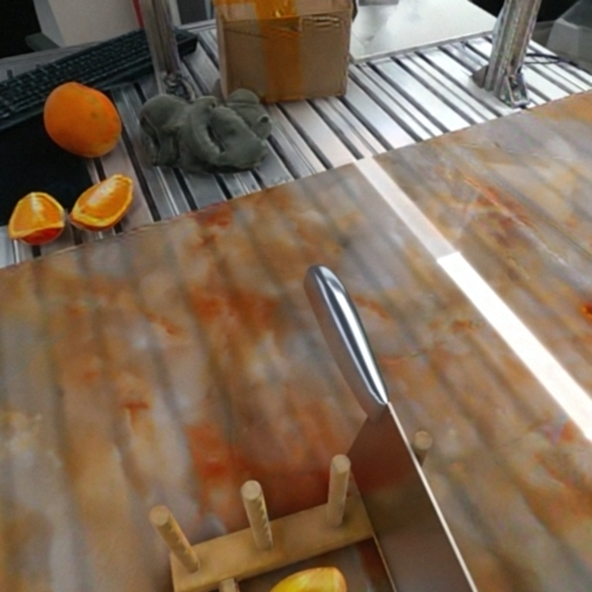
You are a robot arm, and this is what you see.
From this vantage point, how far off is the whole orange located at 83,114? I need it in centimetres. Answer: 56.2
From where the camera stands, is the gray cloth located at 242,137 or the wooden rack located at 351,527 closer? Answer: wooden rack
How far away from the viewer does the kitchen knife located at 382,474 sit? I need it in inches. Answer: 11.8
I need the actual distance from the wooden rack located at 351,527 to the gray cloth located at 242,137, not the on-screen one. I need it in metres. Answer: 0.431
